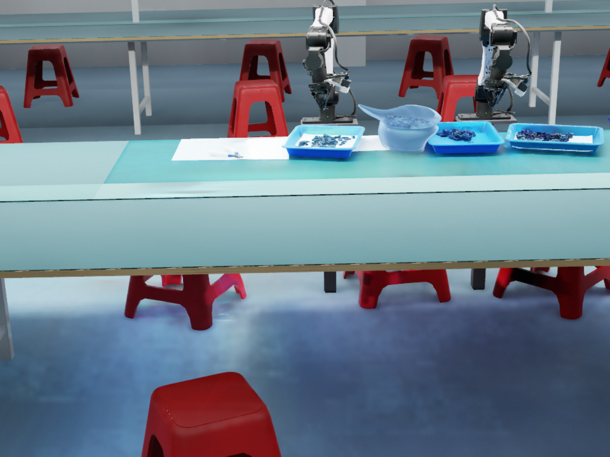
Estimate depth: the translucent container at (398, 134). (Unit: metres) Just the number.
3.41
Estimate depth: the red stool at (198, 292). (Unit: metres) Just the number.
3.74
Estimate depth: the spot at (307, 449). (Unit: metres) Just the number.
2.97
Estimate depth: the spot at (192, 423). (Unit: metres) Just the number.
2.28
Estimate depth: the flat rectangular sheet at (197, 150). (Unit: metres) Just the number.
3.51
